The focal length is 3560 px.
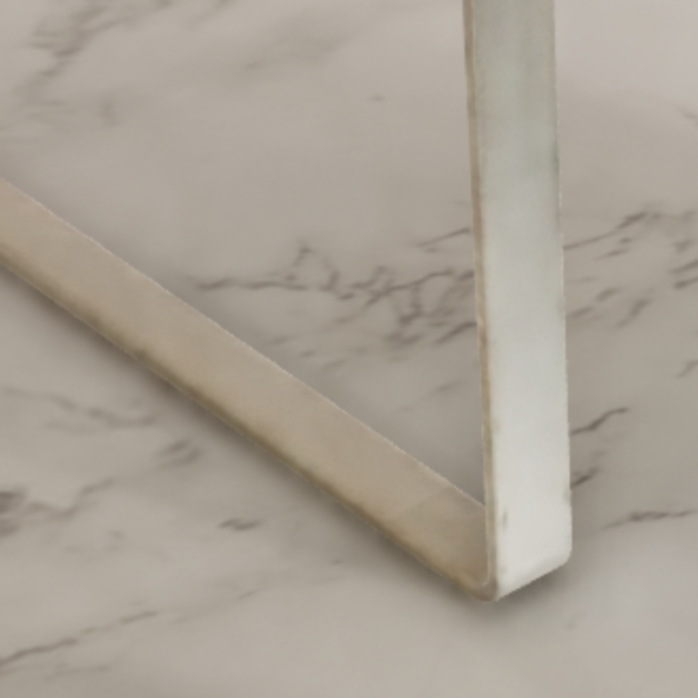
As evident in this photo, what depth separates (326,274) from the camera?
1.601 ft

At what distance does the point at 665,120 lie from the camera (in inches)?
20.44

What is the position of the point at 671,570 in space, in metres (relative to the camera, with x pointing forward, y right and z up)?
(0.427, 0.039, -0.026)

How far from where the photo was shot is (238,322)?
1.571 feet

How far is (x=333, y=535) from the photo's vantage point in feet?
1.43

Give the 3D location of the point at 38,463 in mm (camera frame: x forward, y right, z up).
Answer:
(453, -39, -15)

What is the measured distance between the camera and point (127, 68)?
541 mm

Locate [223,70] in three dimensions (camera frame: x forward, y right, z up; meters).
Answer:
(0.539, -0.019, 0.042)

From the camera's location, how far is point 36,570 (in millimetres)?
434

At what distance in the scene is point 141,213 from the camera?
50.4cm

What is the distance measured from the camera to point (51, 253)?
492mm

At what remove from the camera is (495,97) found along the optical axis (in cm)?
38.3
